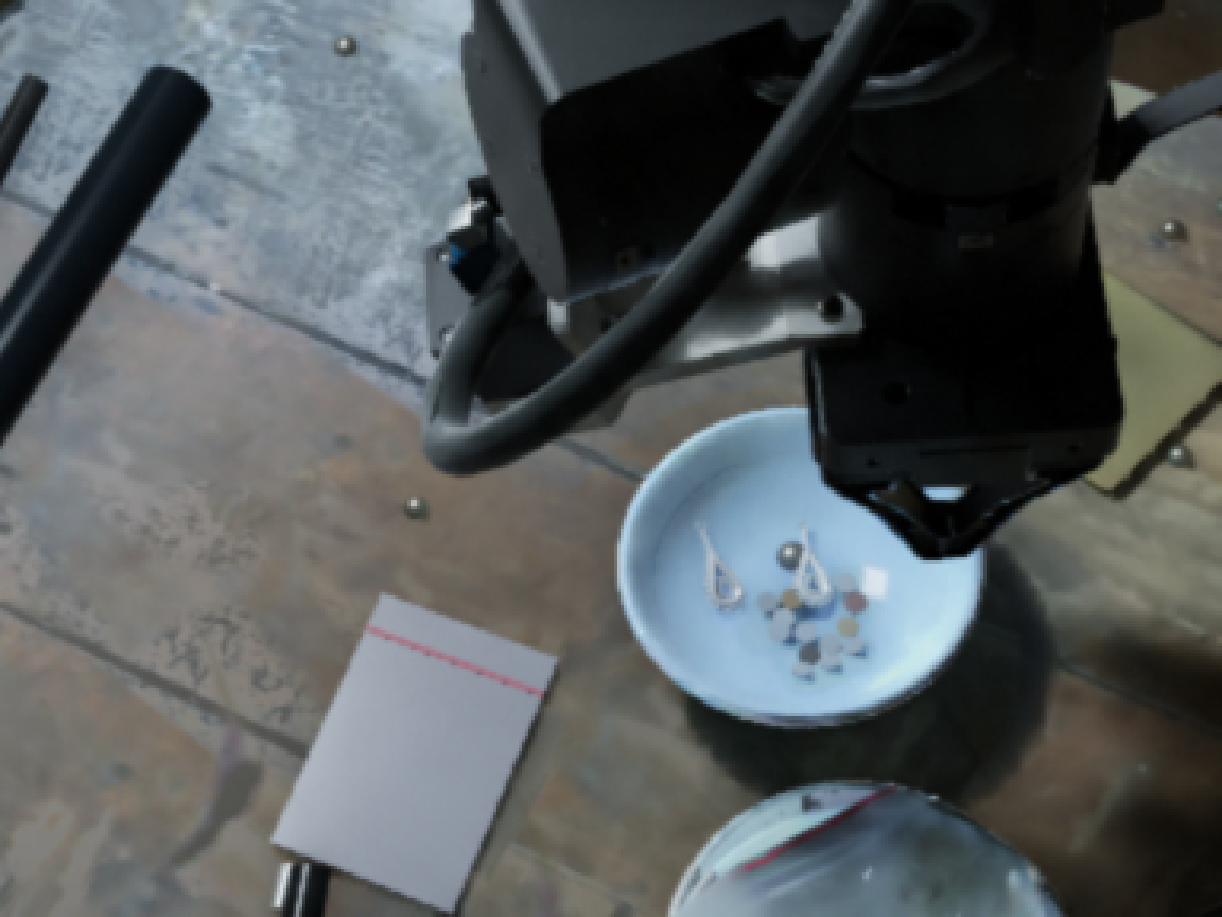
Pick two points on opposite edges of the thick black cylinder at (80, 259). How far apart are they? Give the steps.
Physical size ≈ 2.1 cm
Endpoints: (41, 235), (107, 276)
Size in pixels = √((107 - 41)² + (276 - 235)²) = 78 px
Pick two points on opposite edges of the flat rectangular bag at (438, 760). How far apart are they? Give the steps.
Physical size ≈ 5.0 cm
Endpoints: (327, 714), (505, 788)
Size in pixels = √((505 - 327)² + (788 - 714)²) = 193 px
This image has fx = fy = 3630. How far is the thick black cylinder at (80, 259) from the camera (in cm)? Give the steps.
Distance = focal length × physical size / size in pixels = 3630 × 2.1 / 78 = 97.7 cm
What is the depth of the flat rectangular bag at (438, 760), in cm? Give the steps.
Distance = focal length × physical size / size in pixels = 3630 × 5.0 / 193 = 94.0 cm
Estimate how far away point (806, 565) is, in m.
0.925
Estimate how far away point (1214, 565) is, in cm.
92.8
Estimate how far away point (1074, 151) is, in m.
0.728
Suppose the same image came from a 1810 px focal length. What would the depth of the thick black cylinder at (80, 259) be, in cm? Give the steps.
Distance = focal length × physical size / size in pixels = 1810 × 2.1 / 78 = 48.7 cm
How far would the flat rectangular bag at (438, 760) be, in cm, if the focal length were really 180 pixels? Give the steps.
Distance = focal length × physical size / size in pixels = 180 × 5.0 / 193 = 4.7 cm
